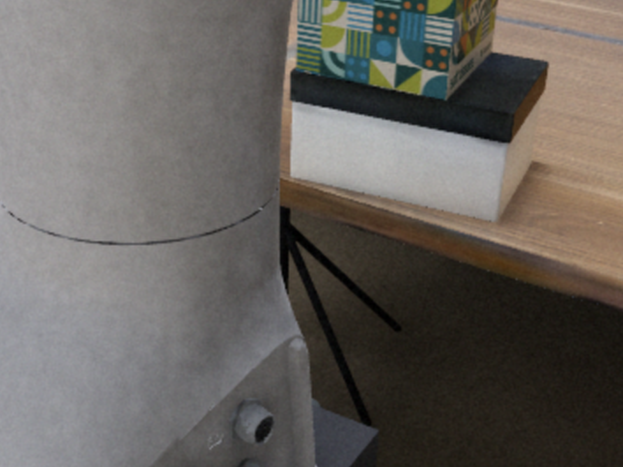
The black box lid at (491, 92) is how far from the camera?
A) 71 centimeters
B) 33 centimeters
A
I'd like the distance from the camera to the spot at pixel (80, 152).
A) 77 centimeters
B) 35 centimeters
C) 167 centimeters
B
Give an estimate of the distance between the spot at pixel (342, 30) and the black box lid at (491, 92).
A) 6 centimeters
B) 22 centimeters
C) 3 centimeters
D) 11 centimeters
D
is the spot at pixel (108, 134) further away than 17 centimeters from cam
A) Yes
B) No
A
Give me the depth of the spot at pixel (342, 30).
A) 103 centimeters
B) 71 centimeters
B
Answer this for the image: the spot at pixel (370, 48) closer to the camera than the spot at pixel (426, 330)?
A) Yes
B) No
A
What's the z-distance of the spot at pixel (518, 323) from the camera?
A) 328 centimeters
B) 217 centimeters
B
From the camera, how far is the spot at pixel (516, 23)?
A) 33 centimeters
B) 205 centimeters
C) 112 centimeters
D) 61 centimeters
C
